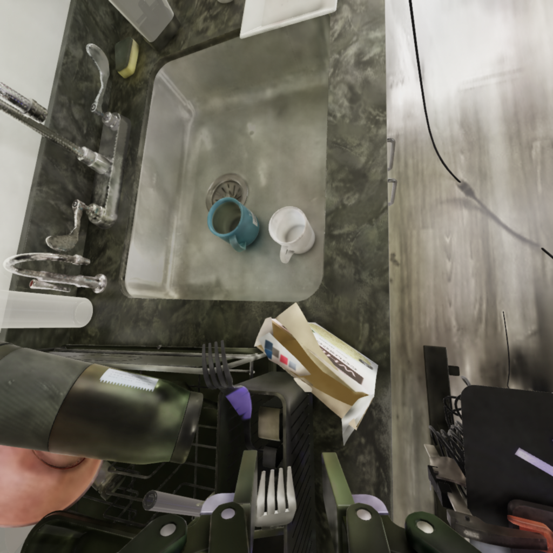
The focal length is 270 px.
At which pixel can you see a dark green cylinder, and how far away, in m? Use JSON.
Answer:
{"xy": [88, 398], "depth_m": 0.222}

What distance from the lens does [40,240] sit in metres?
0.493

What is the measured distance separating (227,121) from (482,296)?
1.055 m

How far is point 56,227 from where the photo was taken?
519 millimetres

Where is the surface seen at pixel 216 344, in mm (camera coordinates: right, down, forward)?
(-49, 56, 217)

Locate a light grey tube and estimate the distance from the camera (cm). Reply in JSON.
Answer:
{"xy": [163, 499], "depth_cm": 15.6}

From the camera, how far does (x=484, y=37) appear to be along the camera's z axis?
114.3 centimetres

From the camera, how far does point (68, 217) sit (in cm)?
53.9

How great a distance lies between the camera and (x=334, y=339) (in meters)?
0.325

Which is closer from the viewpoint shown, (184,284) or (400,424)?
(184,284)

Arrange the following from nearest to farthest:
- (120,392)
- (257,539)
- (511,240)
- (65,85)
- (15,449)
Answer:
(120,392) < (257,539) < (15,449) < (65,85) < (511,240)

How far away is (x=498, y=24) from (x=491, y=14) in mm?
61

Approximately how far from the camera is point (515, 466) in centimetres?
36.4

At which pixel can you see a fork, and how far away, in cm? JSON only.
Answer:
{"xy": [262, 521], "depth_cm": 18.3}

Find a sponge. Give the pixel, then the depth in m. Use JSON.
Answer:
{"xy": [126, 60], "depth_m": 0.589}

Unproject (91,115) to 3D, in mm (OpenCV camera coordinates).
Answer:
(-407, -353, 585)

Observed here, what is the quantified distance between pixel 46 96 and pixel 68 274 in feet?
1.141

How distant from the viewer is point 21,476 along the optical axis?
0.301 meters

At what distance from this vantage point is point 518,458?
1.194 feet

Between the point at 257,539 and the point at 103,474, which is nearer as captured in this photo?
the point at 257,539

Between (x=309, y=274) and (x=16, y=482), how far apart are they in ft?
1.611
